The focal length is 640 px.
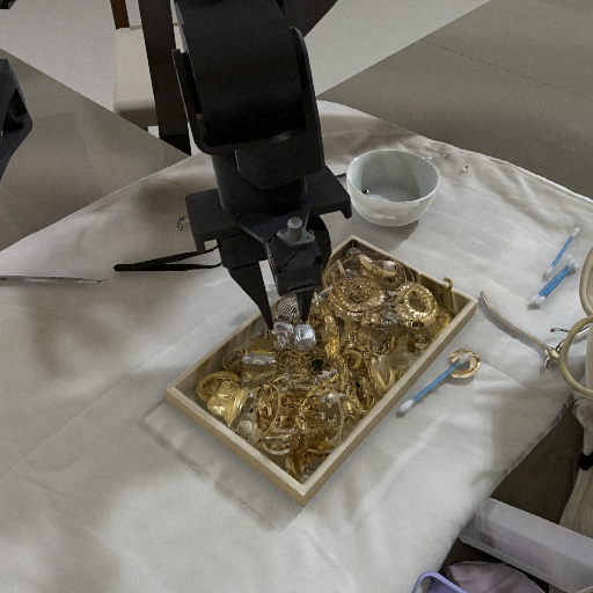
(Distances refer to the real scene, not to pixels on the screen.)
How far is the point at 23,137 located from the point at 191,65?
246 mm

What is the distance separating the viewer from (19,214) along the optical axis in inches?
25.90

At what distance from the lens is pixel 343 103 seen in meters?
0.823

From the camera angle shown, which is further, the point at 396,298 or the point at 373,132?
the point at 373,132

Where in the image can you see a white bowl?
(414, 184)

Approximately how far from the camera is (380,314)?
0.501 m

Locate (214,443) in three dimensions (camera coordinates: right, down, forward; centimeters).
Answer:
(-5.5, 9.9, 43.4)

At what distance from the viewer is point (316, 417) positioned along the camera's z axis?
432 millimetres

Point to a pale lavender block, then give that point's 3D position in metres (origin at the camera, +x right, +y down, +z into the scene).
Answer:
[569,551], at (0.155, 0.145, 0.364)

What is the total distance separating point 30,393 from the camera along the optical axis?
463 millimetres

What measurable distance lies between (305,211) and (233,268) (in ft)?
0.196

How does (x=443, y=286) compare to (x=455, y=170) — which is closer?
(x=443, y=286)

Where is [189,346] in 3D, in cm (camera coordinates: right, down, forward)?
(-8.2, 3.9, 49.4)

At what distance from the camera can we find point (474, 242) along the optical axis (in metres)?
0.582

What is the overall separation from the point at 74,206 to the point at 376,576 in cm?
48.1

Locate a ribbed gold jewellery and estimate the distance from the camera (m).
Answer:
(427, 315), 0.501 m

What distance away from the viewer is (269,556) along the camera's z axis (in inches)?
14.95

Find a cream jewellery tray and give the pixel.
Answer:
[253,329]

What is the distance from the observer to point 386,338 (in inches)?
19.12

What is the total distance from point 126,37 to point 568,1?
106.3 centimetres
